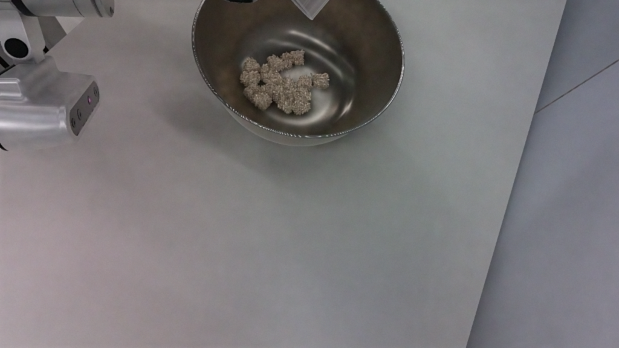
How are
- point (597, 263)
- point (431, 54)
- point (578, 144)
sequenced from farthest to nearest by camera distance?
1. point (431, 54)
2. point (578, 144)
3. point (597, 263)

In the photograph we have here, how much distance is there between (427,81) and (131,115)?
0.403 metres

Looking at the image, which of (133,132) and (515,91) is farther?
(515,91)

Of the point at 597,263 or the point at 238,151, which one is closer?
the point at 597,263

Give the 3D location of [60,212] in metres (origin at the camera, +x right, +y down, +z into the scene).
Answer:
(-0.261, 0.041, 0.361)

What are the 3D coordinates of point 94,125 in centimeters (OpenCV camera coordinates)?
(-24.8, -5.6, 39.9)

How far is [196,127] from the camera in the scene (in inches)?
16.53

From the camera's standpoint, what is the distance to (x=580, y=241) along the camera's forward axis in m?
0.325

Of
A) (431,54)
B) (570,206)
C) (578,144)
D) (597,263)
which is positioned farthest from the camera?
(431,54)

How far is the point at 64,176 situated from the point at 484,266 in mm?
496

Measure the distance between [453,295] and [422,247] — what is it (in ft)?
0.212

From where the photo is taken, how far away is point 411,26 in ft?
1.771

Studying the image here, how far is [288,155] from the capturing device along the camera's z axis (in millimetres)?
429

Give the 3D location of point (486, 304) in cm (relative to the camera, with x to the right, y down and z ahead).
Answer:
(20.5, 15.2, 40.2)

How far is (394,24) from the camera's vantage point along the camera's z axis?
0.381 metres

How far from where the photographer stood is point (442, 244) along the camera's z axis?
426mm

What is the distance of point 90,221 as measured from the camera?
14.32 inches

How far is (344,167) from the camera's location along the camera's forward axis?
0.438 meters

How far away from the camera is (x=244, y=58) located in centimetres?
43.1

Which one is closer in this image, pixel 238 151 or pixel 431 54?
pixel 238 151

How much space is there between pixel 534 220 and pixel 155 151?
0.447m

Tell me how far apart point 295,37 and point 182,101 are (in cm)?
16.7

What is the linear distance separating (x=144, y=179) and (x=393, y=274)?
0.305 meters
